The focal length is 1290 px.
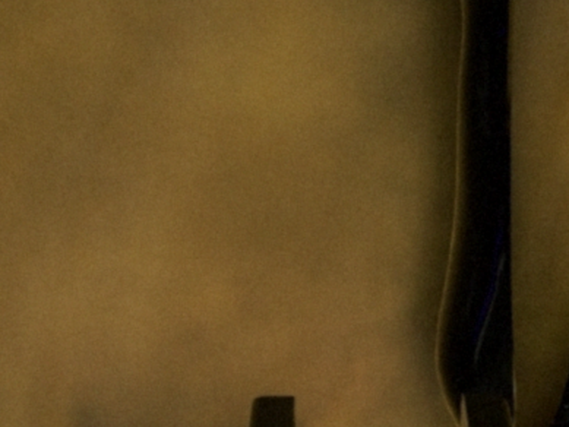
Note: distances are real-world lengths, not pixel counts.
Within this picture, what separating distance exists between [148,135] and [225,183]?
1.7 centimetres

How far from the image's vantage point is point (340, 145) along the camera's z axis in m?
0.23

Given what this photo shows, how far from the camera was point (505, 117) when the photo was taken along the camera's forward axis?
21.4 centimetres

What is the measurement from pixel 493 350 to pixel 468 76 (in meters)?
0.05

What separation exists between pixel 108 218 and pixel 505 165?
0.07 meters

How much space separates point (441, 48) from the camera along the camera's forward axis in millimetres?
231

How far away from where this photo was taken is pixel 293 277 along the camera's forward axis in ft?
0.80

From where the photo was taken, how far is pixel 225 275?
0.24 m

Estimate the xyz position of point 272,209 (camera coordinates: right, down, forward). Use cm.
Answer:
(-0.2, -0.1, 23.7)

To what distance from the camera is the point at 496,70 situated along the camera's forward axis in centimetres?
21.2

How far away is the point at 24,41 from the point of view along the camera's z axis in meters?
0.21

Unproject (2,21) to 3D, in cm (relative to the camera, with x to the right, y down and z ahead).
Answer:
(-4.6, -3.1, 21.2)

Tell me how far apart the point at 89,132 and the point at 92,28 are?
1.8 centimetres

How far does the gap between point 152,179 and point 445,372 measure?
6.5 cm

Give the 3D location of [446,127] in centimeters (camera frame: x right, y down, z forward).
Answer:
(3.0, -1.6, 23.7)

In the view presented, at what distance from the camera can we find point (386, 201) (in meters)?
0.24

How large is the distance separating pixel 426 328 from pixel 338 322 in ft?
0.06

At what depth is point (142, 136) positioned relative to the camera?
0.23 metres
